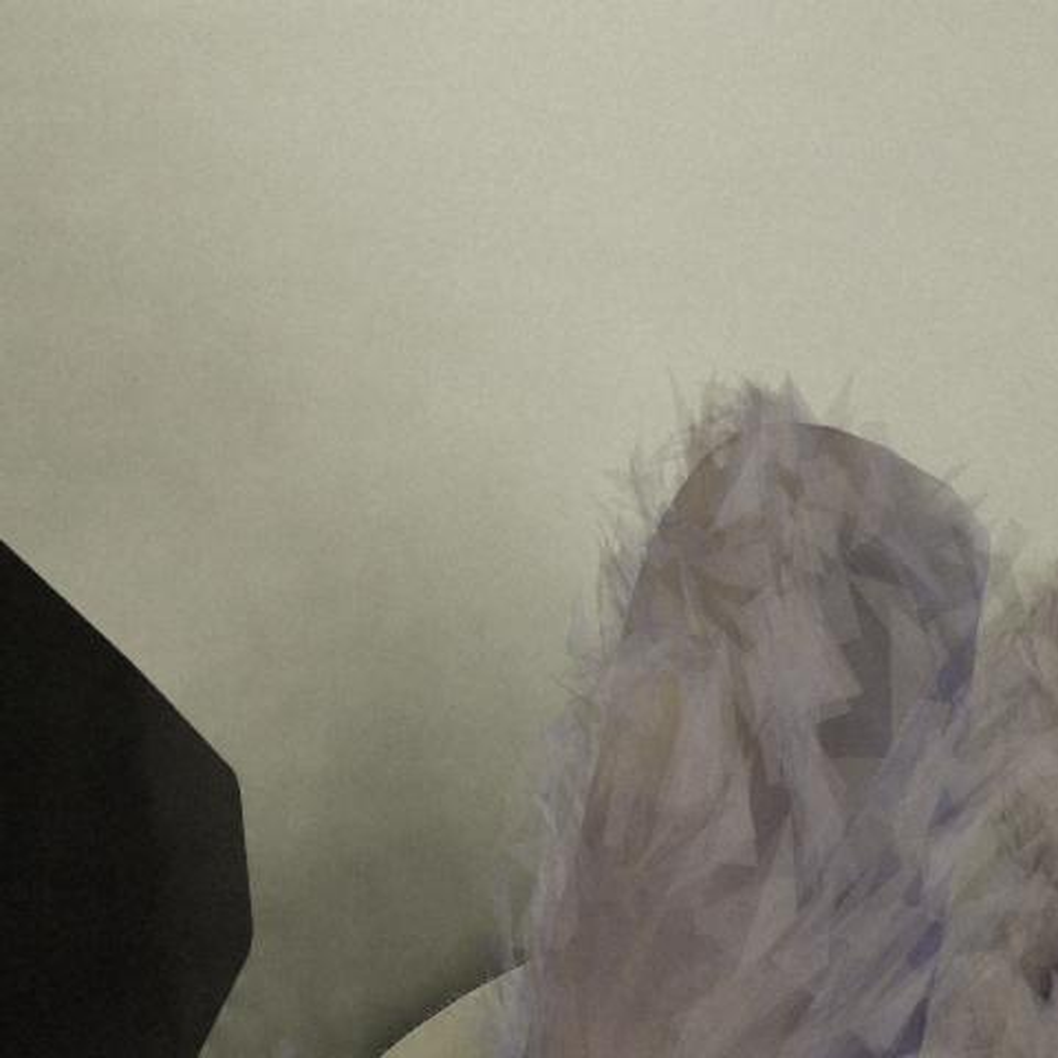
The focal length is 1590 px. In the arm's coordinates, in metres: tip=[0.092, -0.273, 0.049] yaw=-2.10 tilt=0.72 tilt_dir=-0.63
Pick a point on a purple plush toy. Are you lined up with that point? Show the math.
Purple plush toy: pixel (724, 704)
Spot straight below the gripper: (698, 960)
Offset right in the image ~ 0.002 m
Offset up in the image ~ 0.022 m
Image right, in the arm's axes = (cos(yaw), sin(yaw)) = (cos(-2.10), sin(-2.10)) = (-0.505, -0.863)
Image up, in the arm's axes = (-sin(yaw), cos(yaw)) = (0.863, -0.505)
Move = offset right * image right + offset up * image up = 0.002 * (-0.505, -0.863) + 0.022 * (0.863, -0.505) = (0.018, -0.013) m
Goal = tip + move = (0.092, -0.273) + (0.018, -0.013) = (0.110, -0.286) m
Distance to move = sqrt(0.018**2 + (-0.013)**2) = 0.022 m
Lined up (within 0.02 m)? 0.022 >= 0.02, so no
